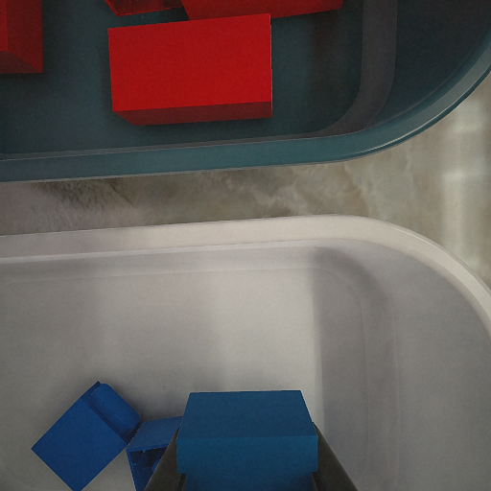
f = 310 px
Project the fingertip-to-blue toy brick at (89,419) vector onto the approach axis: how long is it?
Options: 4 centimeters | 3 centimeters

4 centimeters

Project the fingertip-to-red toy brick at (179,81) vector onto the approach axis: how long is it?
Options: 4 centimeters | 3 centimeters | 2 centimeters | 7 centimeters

7 centimeters

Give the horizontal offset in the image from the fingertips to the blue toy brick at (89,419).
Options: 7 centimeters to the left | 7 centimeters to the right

7 centimeters to the left

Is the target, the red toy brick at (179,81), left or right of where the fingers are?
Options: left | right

left

